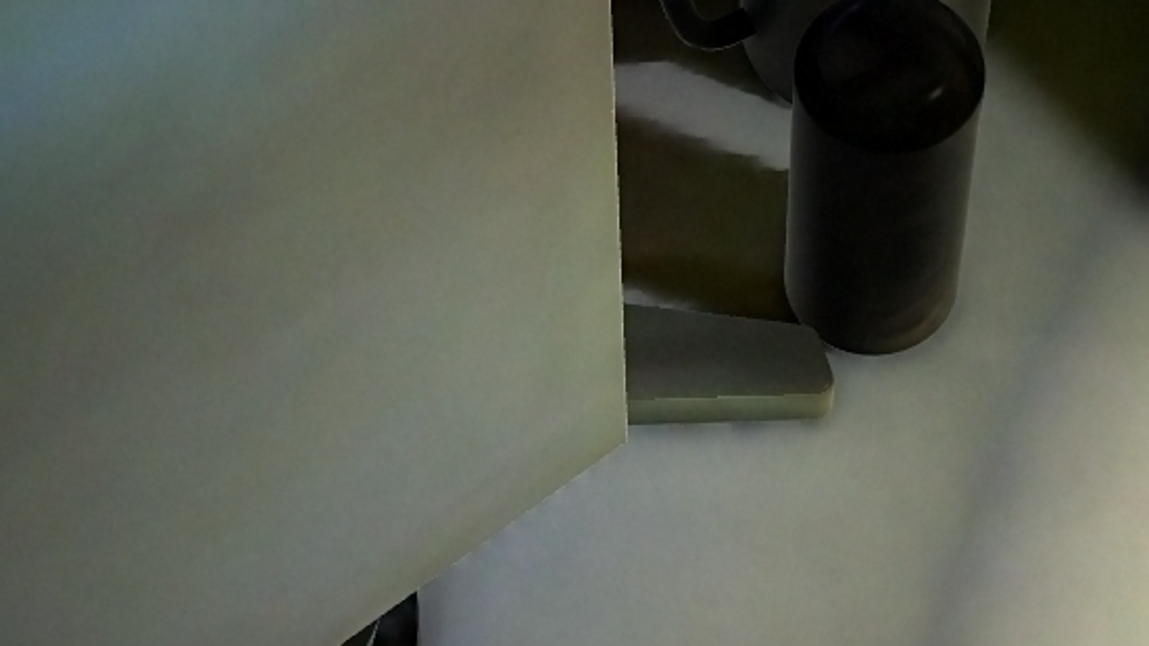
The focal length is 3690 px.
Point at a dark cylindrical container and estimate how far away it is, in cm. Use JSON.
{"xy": [847, 284], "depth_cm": 159.1}
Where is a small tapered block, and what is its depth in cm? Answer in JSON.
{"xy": [718, 376], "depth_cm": 161.6}
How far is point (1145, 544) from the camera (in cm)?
160.0
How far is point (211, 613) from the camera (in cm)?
104.7
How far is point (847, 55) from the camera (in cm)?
148.6
